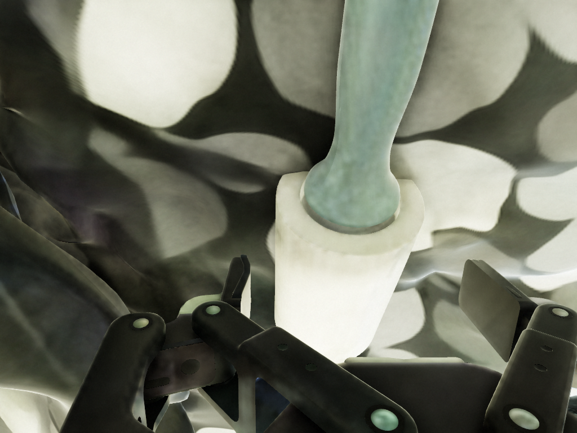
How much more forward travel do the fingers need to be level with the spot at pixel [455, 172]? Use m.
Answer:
0.011 m
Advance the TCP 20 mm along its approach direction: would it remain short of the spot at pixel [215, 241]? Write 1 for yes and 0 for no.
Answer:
1
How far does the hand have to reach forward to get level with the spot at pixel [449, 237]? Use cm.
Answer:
3.0 cm
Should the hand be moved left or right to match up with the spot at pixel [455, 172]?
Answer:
right
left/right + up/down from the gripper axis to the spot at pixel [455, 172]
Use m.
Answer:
right: 0.045 m / up: 0.039 m
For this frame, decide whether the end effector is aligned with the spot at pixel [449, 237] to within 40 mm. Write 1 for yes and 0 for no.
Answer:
0
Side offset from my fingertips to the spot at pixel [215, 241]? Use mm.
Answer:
left: 64 mm
